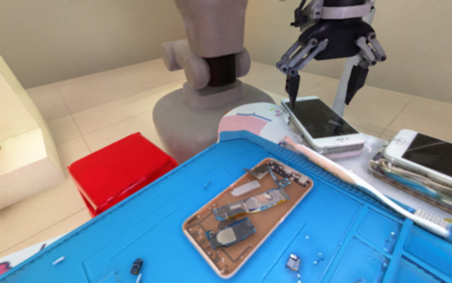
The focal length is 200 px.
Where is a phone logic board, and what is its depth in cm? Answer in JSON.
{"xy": [254, 203], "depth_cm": 23.2}
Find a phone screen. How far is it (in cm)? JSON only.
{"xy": [438, 153], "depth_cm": 22.4}
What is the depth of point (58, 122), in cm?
136.1
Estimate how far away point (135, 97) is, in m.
1.643
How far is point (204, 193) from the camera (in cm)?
25.9
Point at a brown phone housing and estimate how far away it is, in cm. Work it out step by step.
Position in the image: (194, 229)
Opposite edges: (226, 188), (271, 234)
Span in pixels = √((271 - 226)² + (234 - 188)²) = 64 px
Actual span ≈ 7.6 cm
Distance from the camera = focal length · actual span / span in pixels = 200 · 7.6 / 64 = 23.8 cm
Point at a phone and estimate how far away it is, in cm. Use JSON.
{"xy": [306, 118], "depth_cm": 33.5}
